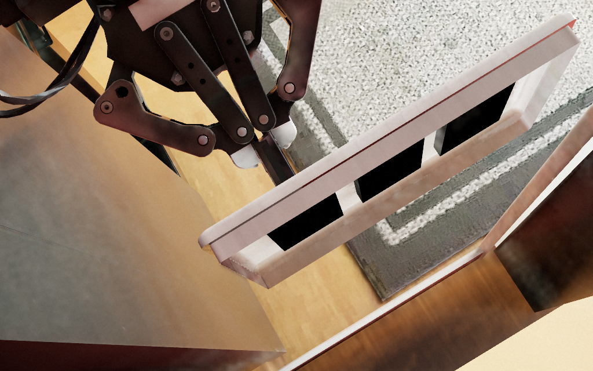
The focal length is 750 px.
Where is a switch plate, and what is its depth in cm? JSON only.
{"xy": [281, 218], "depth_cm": 29.1}
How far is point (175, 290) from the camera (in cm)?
82.4
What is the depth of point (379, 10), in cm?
161.6
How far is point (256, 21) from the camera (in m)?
0.358
